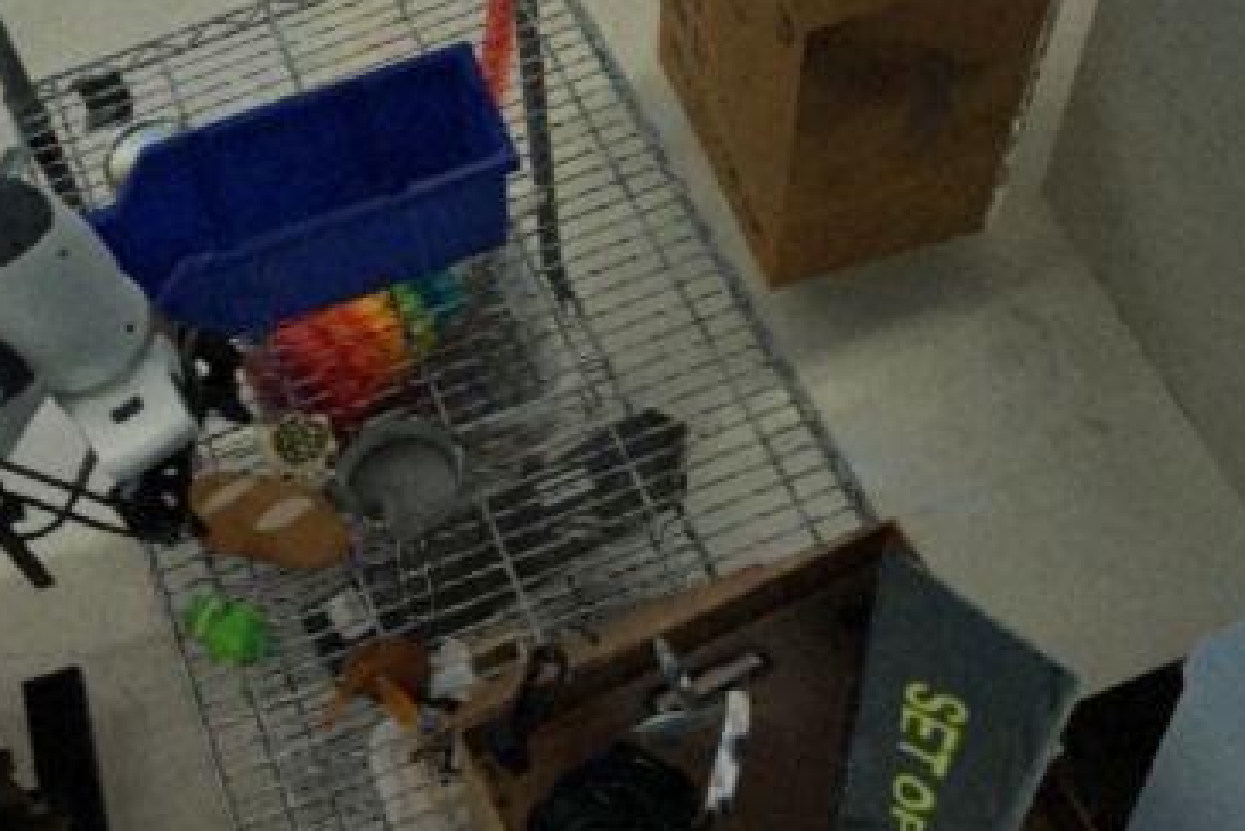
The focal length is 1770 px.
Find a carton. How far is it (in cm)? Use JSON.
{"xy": [778, 35], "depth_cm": 195.7}
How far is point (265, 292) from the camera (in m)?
1.44
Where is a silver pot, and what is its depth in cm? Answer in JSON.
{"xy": [422, 463], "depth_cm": 140.4}
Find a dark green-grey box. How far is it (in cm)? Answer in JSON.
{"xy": [925, 740], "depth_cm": 98.5}
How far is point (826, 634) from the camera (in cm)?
110.7
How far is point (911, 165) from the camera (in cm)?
211.6
